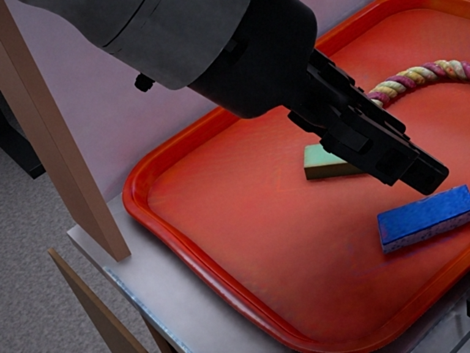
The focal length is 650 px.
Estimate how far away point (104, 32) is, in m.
0.32
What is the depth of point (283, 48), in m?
0.34
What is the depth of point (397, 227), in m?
0.46
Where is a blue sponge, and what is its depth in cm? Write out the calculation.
Position in the image: (411, 222)
Edges: (418, 200), (431, 237)
Span in pixels = √((431 - 418)² + (237 - 200)²) = 39 px
Actual span ≈ 2.8 cm
Distance from the camera = focal length · actual span / span in pixels = 650 · 2.8 / 39 = 46.7 cm
